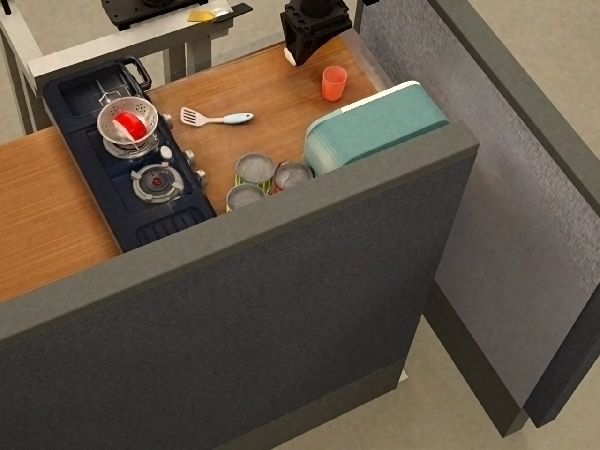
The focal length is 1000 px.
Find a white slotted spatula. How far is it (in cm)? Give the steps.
Position in the image: (237, 118)
Edge pixels: (180, 115), (243, 121)
Size in the image = sqrt((243 - 180)^2 + (121 - 115)^2) = 63 px
Real size ≈ 10.7 cm
Depth = focal length * real size / size in the image = 1000 * 10.7 / 63 = 169.8 cm
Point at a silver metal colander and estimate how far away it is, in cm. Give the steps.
Position in the image: (115, 133)
Edge pixels: (99, 113), (155, 129)
Size in the image = sqrt((155 - 99)^2 + (129 - 113)^2) = 58 px
Real size ≈ 9.8 cm
Depth = focal length * real size / size in the image = 1000 * 9.8 / 58 = 169.0 cm
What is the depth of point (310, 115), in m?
1.758
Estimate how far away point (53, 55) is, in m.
1.792
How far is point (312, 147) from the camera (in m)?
1.567
